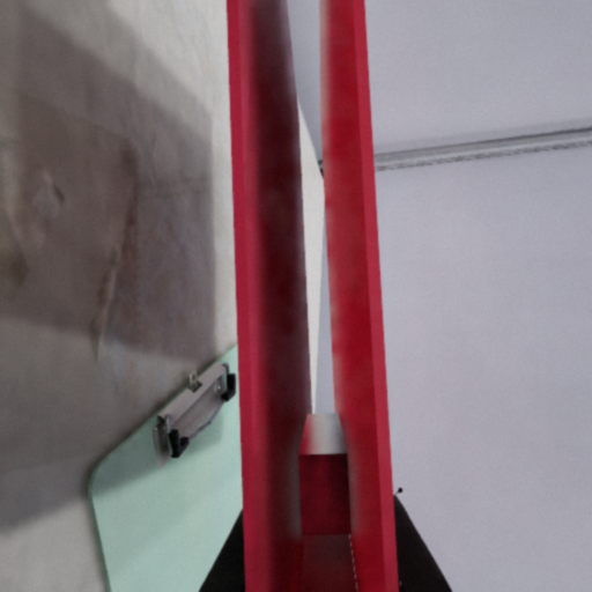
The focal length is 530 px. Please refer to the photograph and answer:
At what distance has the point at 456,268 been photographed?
0.755 metres

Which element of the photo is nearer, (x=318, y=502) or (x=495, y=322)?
(x=318, y=502)

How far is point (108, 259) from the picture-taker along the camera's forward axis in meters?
0.267

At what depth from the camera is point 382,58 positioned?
694mm

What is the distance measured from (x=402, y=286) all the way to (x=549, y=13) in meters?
0.377

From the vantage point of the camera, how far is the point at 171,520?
30.5 centimetres

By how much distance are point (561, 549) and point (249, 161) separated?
65.3 centimetres

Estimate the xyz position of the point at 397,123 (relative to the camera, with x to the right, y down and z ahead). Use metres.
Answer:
(0.151, -0.258, 0.793)

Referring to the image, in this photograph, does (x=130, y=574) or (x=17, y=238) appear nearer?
(x=17, y=238)

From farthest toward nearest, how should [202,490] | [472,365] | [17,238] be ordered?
[472,365]
[202,490]
[17,238]

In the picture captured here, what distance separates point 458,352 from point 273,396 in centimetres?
64.6

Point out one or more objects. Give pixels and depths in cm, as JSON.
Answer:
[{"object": "red folder", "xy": [334, 479], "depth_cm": 16.9}]

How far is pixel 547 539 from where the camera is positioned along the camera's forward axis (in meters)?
0.586

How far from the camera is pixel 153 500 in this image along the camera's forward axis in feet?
0.944

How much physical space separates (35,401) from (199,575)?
0.185 metres

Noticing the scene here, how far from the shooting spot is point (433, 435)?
2.181 feet

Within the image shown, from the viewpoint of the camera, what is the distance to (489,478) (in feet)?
2.058

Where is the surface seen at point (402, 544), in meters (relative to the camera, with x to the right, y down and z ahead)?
(0.016, 0.038, 0.081)
